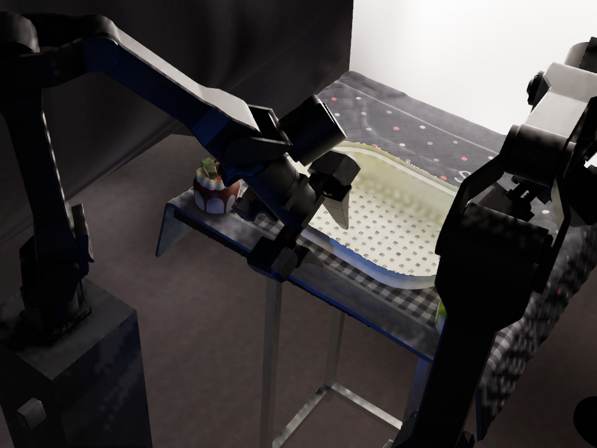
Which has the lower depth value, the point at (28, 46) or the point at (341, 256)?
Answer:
The point at (28, 46)
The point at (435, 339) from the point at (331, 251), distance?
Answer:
Approx. 18.3 centimetres
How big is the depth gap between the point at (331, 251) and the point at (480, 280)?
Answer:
Approx. 50.1 centimetres
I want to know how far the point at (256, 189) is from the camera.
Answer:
Approx. 93.6 centimetres
